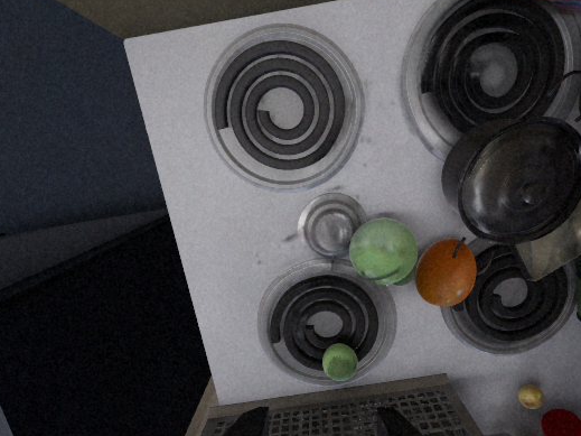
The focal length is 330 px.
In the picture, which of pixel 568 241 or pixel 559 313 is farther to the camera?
pixel 559 313

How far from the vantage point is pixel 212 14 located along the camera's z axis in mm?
247

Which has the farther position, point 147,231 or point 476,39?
point 147,231

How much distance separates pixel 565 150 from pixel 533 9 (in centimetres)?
11.1

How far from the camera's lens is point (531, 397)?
0.948 ft

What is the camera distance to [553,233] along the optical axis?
0.843 ft

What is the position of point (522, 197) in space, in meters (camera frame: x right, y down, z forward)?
(0.162, -0.014, 0.218)

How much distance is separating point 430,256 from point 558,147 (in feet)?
0.375

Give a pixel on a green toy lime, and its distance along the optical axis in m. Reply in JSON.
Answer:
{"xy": [336, 363], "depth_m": 0.266}

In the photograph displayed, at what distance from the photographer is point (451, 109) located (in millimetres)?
250

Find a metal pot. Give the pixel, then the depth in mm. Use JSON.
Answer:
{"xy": [459, 154], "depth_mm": 237}

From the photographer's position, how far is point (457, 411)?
26.7 cm

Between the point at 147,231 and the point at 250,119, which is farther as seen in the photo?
the point at 147,231

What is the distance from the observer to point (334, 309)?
290mm

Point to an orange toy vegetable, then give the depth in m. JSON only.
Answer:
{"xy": [459, 279], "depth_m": 0.240}

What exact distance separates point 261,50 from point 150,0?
2.98 inches

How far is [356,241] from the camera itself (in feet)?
0.828

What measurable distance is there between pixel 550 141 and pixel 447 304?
0.436ft

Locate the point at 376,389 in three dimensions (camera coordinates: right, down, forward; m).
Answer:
(0.084, 0.165, 0.310)

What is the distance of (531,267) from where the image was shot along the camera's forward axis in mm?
257
